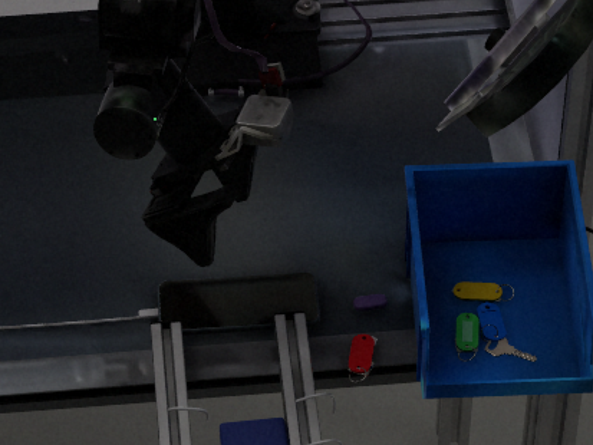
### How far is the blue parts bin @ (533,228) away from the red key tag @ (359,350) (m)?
Estimated: 0.23m.

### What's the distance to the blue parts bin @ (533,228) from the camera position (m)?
About 2.44m.

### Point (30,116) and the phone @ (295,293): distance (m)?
I get 0.38m.

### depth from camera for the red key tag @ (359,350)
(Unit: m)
2.35m from the camera.

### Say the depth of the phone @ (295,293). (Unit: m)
The phone @ (295,293) sits about 2.39m away.

